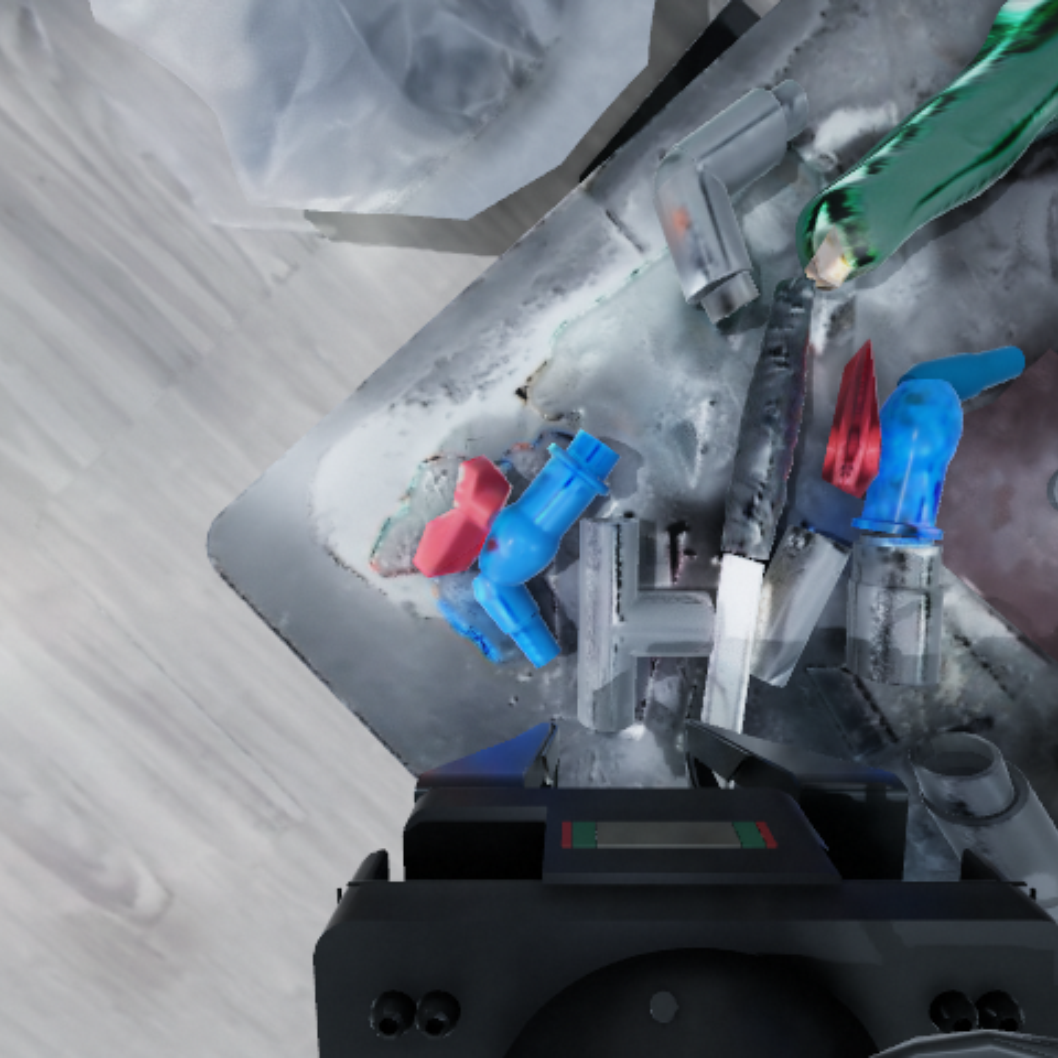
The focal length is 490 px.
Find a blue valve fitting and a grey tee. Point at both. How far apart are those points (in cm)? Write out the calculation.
Blue valve fitting: at (924, 433), depth: about 18.1 cm
Grey tee: at (644, 620), depth: about 19.2 cm
Offset across the image: about 12.4 cm
Depth offset = 19.2 - 18.1 = 1.1 cm
Total distance = sqrt(offset across the image^2 + depth offset^2) = sqrt(12.4^2 + 1.1^2) = 12.4 cm
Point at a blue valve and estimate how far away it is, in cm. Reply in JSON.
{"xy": [567, 479], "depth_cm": 18.6}
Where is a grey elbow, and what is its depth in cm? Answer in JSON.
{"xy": [719, 272], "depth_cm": 18.0}
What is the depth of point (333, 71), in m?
0.329
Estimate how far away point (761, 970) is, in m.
0.063
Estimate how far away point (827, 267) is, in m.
0.191
